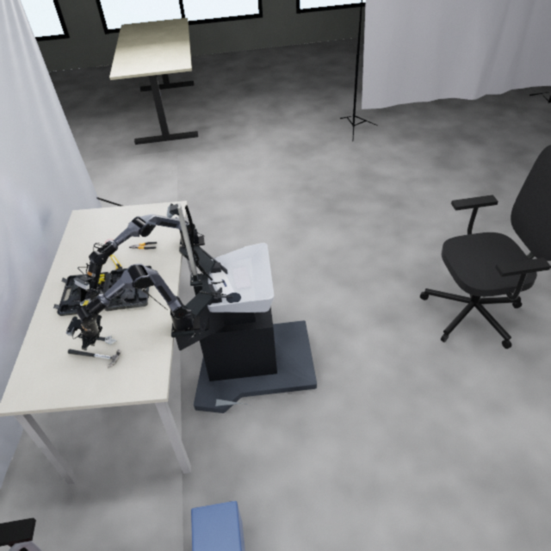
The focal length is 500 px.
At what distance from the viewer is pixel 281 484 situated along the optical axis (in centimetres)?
254.4

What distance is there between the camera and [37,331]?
2374 millimetres

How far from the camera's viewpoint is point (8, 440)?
8.558 feet

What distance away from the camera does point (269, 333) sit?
2684 millimetres

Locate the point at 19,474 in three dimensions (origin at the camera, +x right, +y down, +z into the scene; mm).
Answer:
(-1355, 1054, 2653)

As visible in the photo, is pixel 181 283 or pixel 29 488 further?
pixel 181 283

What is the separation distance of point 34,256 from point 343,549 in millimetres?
2366

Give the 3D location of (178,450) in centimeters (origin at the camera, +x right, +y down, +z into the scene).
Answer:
(-47.1, 85.1, 243.8)

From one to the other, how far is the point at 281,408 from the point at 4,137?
7.209 ft

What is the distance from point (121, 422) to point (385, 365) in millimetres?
1573

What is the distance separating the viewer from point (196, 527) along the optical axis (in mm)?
2176

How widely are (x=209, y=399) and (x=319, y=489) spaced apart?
2.547 feet

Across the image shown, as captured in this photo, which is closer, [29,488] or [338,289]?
[29,488]

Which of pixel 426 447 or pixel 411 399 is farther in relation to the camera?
pixel 411 399

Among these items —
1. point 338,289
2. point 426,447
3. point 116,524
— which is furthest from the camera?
point 338,289

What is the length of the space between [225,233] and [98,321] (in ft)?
6.48

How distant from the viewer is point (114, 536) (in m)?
2.40

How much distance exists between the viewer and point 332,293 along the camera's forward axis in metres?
3.48

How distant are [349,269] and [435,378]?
3.406ft

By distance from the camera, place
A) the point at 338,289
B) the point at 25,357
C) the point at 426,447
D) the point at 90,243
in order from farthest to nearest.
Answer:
the point at 338,289 > the point at 90,243 > the point at 426,447 > the point at 25,357

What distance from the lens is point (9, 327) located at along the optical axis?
2.73 metres

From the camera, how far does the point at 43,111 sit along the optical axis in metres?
3.34

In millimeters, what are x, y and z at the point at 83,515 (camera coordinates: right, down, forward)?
(-949, 1187, 2484)
